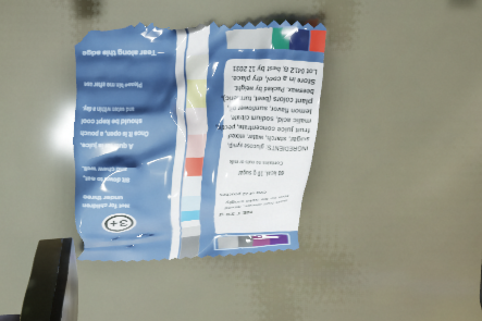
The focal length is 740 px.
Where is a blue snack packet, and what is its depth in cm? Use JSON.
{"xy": [235, 142], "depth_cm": 20.1}
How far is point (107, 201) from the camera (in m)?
0.207
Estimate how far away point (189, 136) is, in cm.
19.9
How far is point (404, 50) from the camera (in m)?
0.201
